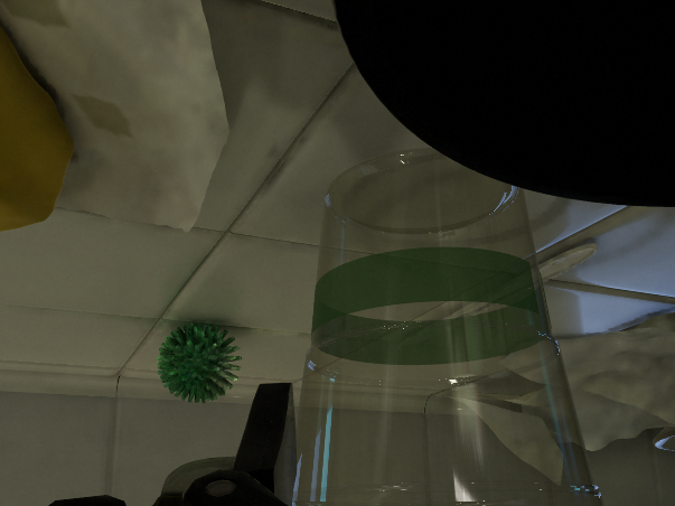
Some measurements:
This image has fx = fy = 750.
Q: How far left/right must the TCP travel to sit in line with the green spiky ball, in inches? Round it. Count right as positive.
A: -4
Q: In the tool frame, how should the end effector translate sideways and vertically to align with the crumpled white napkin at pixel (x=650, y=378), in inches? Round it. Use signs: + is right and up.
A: (5, -4)
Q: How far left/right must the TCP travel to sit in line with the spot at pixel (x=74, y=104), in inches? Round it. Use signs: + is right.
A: -4
